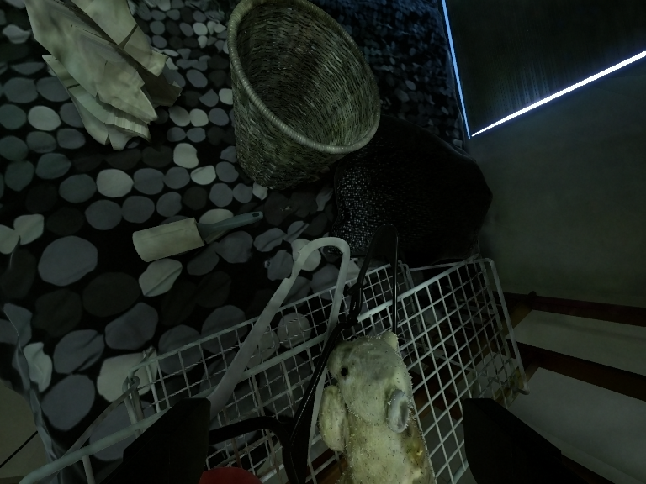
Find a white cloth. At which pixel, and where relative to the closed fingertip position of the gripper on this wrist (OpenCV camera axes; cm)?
(92, 34), offset (-35.3, -37.3, 24.4)

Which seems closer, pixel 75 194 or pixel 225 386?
pixel 225 386

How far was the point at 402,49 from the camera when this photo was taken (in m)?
0.856

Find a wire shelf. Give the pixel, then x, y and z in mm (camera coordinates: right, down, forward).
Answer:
(462, 468), at (185, 302, 279)

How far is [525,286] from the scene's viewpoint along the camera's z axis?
102.4 cm

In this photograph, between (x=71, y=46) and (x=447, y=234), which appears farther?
(x=447, y=234)

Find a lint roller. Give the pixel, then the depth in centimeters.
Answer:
(170, 236), 39.0 centimeters

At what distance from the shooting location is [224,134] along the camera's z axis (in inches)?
20.30

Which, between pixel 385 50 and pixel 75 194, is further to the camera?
pixel 385 50

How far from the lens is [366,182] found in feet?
1.863

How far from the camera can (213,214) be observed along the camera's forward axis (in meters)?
0.483

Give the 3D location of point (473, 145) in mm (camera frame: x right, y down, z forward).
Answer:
(767, -492, 1073)

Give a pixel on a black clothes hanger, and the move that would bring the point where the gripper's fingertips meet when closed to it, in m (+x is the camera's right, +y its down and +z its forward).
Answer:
(384,234), offset (0.072, -0.066, 0.186)

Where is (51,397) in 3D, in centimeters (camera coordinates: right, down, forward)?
(-47.8, 27.3, 37.0)

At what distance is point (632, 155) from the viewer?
2.280ft

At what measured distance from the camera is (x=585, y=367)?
615mm

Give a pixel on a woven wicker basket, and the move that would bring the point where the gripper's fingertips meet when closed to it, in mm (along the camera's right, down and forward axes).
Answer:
(267,158), offset (-110, -218, 329)

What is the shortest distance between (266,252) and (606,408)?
1.542 meters

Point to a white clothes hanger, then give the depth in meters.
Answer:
(221, 399), 0.141 meters

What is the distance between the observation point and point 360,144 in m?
0.365

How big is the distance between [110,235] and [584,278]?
154.2 centimetres

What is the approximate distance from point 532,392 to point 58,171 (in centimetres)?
196.7

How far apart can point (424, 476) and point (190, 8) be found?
34.79 inches
